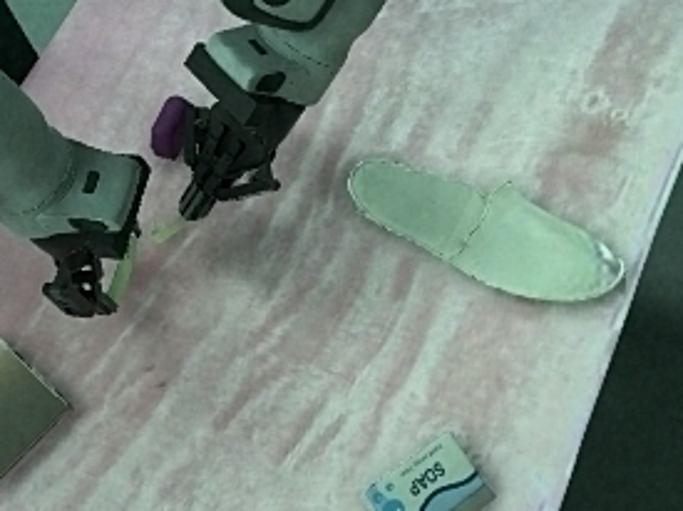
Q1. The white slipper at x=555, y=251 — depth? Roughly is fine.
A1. 115 centimeters.

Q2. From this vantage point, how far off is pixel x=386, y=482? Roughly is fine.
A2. 107 centimeters.

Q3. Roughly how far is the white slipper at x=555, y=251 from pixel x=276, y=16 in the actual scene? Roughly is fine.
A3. 37 centimeters.

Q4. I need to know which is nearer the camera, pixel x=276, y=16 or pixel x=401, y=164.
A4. Pixel x=276, y=16.

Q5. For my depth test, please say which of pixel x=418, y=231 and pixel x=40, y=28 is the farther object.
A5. Pixel x=40, y=28.

